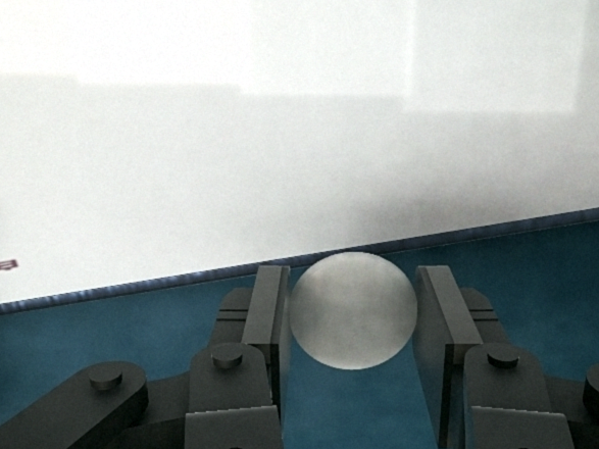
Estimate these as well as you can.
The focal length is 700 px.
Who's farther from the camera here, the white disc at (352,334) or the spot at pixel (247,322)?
the white disc at (352,334)
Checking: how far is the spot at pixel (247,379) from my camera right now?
10.9 cm
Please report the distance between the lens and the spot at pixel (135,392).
10.6 cm
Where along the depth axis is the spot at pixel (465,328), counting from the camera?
12.6 cm
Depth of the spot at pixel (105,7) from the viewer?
18.3 cm
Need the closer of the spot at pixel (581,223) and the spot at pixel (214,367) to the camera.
the spot at pixel (214,367)
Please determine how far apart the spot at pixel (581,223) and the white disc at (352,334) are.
8.9 cm
